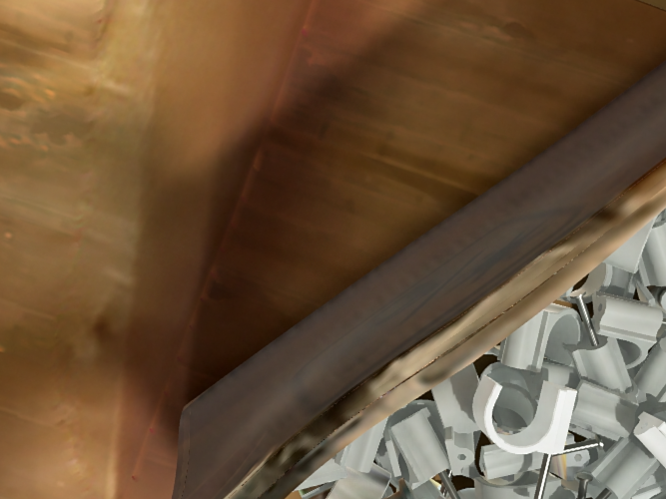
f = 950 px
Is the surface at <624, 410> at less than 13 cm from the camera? No
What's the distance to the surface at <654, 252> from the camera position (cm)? 24.2
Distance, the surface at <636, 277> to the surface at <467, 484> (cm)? 7.3
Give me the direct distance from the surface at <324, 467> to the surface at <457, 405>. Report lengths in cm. 3.7
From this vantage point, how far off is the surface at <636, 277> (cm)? 25.1
